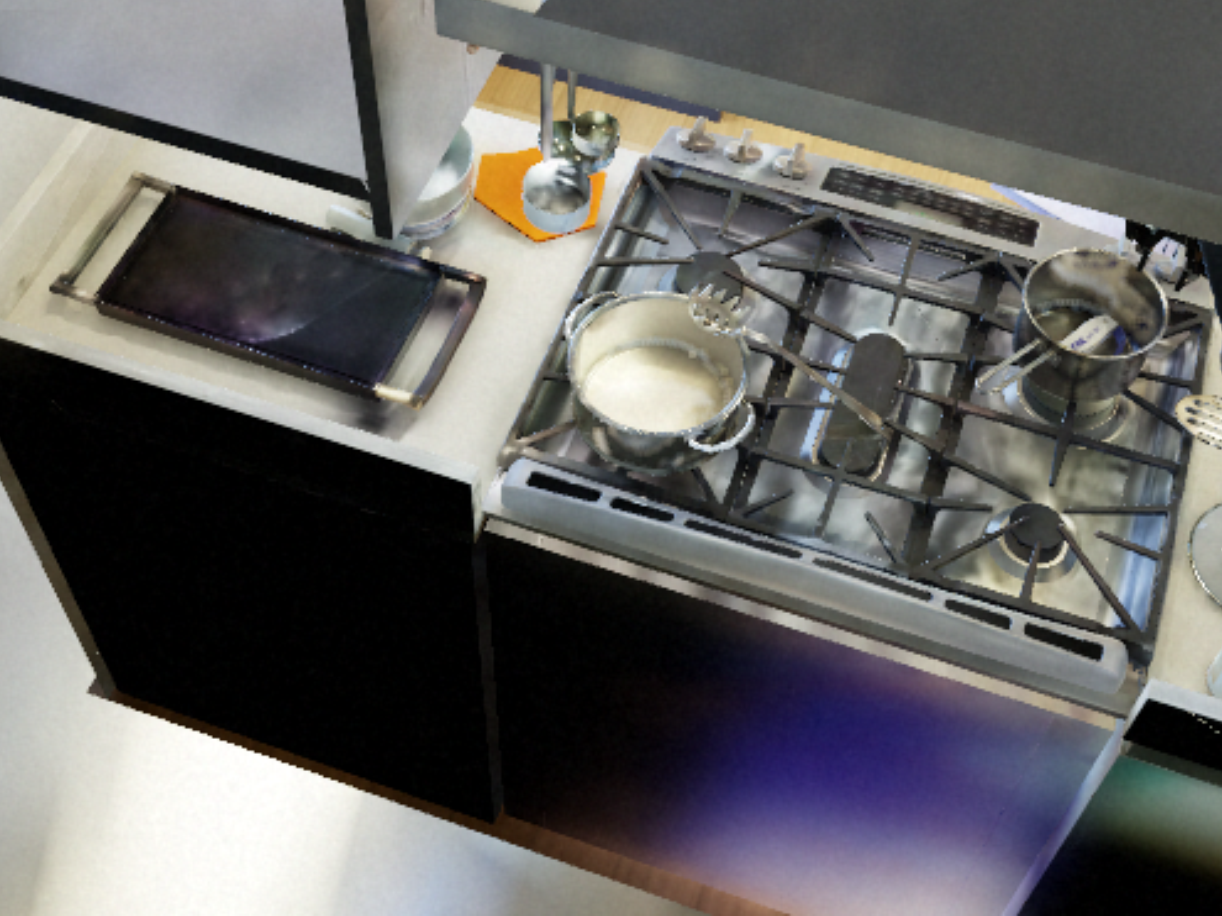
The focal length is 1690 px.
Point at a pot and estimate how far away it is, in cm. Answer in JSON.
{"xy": [1067, 280], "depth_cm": 209.4}
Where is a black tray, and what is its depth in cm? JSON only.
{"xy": [299, 312], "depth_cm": 213.5}
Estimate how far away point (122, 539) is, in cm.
234.9
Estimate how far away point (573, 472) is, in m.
1.979
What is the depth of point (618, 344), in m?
2.070
